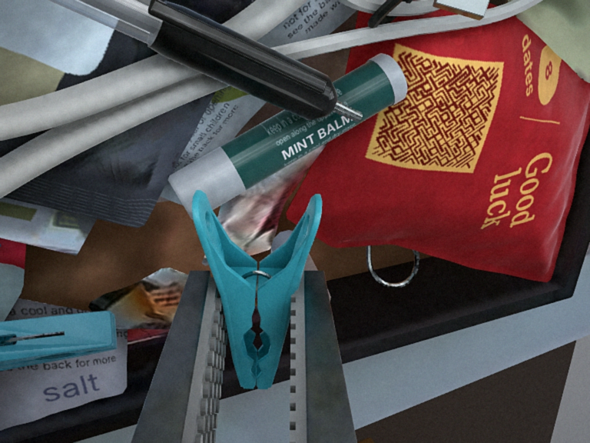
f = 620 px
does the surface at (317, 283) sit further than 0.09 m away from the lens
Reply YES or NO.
YES

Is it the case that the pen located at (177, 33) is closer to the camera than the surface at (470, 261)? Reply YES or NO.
YES

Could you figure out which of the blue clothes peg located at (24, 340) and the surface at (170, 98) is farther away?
the blue clothes peg located at (24, 340)

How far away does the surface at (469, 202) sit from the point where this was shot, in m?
0.212 m

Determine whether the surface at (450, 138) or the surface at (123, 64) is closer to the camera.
the surface at (123, 64)

